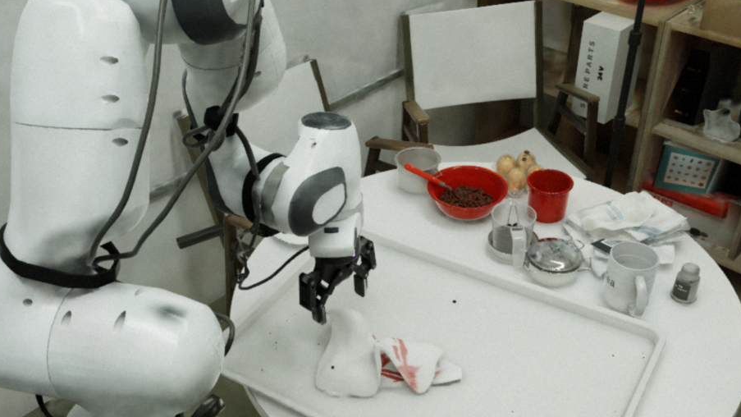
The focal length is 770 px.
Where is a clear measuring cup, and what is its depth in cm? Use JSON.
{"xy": [505, 241], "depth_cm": 144.7}
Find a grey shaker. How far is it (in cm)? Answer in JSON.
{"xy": [691, 272], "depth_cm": 132.4}
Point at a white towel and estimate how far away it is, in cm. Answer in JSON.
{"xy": [349, 353], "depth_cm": 122.4}
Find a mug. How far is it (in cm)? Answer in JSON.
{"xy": [635, 286], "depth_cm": 131.2}
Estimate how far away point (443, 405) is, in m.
1.194
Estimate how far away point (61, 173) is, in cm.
60.2
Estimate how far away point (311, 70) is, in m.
2.145
